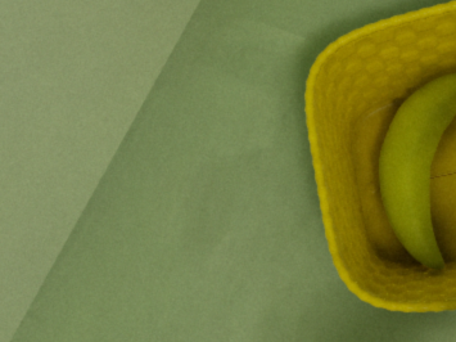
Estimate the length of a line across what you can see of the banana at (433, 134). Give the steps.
True span ≈ 12.6 cm
Endpoints: (402, 244), (451, 73)
Apparent span = √((451 − 402)² + (244 − 73)²) = 178 px
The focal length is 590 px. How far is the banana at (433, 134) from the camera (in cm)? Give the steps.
Distance = focal length × true span ÷ apparent span = 590 × 12.6 ÷ 178 = 41.8 cm
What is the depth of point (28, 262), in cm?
49.6
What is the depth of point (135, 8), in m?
0.445
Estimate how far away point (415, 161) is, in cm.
41.5
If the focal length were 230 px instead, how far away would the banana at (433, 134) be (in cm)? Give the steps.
Distance = focal length × true span ÷ apparent span = 230 × 12.6 ÷ 178 = 16.3 cm
